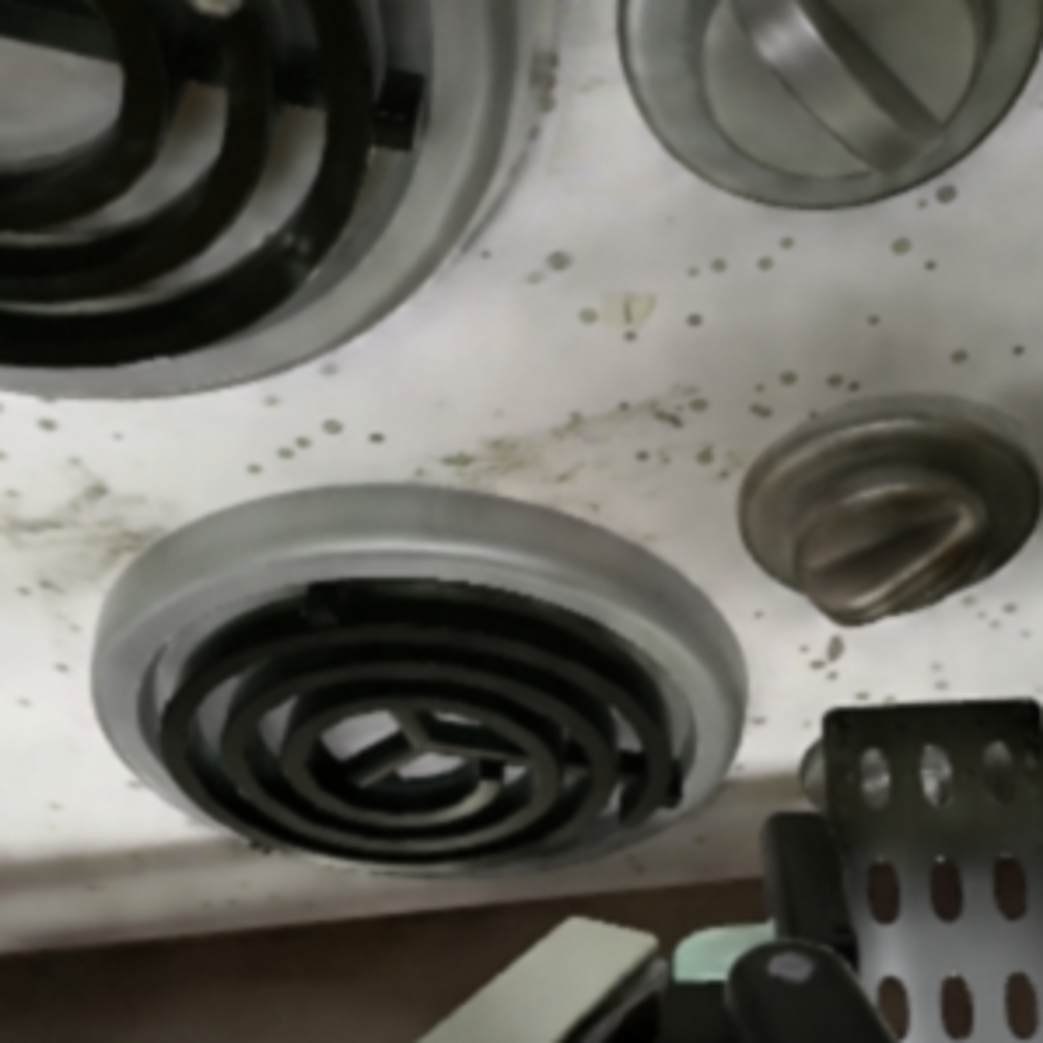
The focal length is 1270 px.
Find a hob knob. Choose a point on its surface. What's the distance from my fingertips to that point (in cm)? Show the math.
Where the fingertips would meet: pixel (937, 876), depth ≈ 16.3 cm
Hob knob: pixel (845, 47), depth ≈ 14.3 cm
Ahead = object depth - fingertip depth = 14.3 - 16.3 = -2.0 cm
Right of the fingertips ≈ -1.4 cm
Down from the fingertips ≈ -10.0 cm
Straight-line distance = √(ahead² + right² + down²) = √((-2.0)² + (-1.4)² + (-10.0)²) = 10.3 cm
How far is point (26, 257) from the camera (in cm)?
16.6
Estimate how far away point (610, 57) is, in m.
0.163
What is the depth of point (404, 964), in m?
0.342
